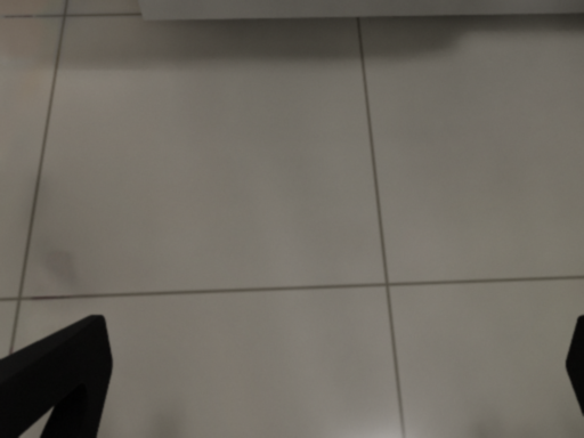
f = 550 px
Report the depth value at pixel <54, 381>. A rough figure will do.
About 4 inches.
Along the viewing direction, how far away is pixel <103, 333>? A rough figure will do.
Pixel <103, 333> sits about 5 inches away.
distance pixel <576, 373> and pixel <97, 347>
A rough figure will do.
They're about 4 inches apart.
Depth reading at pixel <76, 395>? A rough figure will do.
It's 4 inches away.
